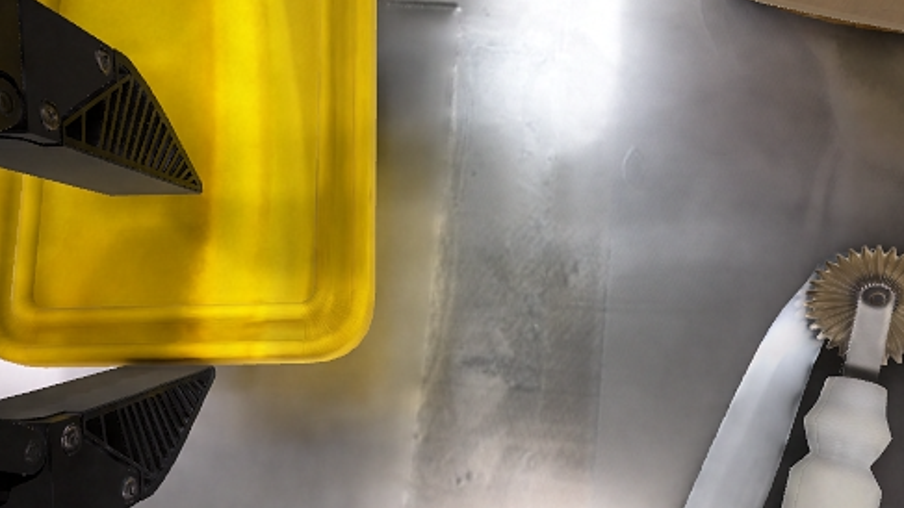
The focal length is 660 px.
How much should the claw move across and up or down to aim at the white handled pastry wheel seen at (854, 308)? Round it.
22cm to the right, 1cm down
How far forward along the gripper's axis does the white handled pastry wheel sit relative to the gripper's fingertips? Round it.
5cm
